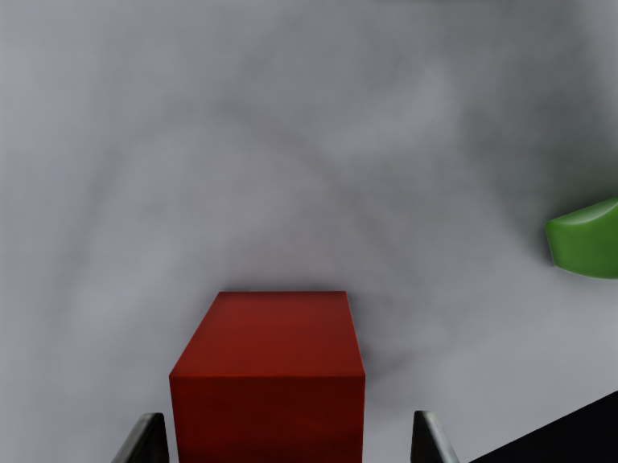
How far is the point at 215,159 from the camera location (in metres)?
0.13

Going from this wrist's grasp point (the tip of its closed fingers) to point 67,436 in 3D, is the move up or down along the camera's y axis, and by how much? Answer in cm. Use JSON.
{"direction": "down", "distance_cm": 3.1}

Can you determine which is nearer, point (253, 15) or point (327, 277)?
point (253, 15)

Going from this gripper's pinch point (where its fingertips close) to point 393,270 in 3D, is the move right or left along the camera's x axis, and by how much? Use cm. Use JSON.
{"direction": "right", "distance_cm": 3.9}

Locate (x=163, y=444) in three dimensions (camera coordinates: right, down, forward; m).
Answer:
(-0.045, 0.066, 0.109)

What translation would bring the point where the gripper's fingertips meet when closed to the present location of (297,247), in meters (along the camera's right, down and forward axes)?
(0.002, -0.055, 0.014)

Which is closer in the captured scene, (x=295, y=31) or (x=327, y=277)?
(x=295, y=31)

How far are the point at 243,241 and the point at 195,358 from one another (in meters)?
0.05

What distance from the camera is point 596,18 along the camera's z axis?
0.12 metres

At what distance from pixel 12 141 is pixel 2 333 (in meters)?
0.08

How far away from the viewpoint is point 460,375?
149mm

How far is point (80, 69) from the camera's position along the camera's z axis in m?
0.12

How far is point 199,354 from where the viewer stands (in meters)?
0.10

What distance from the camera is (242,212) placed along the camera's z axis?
0.434ft

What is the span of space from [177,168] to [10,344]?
0.10 meters

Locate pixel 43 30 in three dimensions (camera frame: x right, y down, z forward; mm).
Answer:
(-88, -67, 118)

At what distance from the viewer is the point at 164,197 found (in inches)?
5.17

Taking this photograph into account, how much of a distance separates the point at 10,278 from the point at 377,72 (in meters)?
0.16

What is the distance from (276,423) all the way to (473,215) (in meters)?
0.10

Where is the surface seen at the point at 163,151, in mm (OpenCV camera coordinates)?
(-52, -29, 127)

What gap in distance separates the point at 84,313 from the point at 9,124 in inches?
2.95

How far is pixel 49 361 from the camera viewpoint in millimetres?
149

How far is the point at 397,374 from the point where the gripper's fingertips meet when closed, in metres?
0.05

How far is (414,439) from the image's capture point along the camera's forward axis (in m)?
0.11
